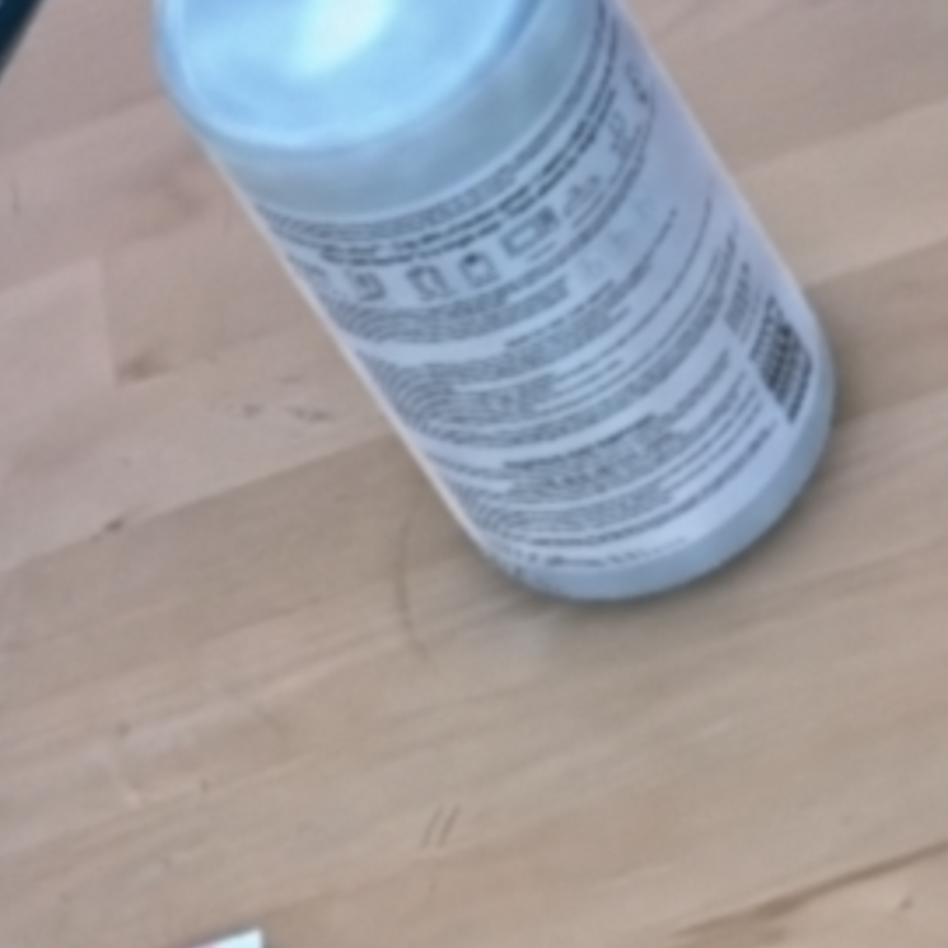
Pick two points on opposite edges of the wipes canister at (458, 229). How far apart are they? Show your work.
Actual size ≈ 10.7 cm
Edges: (318, 316), (678, 94)
Size in pixels = sqrt((678 - 318)^2 + (316 - 94)^2) = 423 px
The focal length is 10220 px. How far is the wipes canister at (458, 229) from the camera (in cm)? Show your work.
Distance = focal length * actual size / size in pixels = 10220 * 10.7 / 423 = 258.5 cm
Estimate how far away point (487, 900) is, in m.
2.634
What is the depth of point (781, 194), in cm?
272.8
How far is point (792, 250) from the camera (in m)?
2.716
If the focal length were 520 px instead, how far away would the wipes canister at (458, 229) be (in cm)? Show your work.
Distance = focal length * actual size / size in pixels = 520 * 10.7 / 423 = 13.2 cm
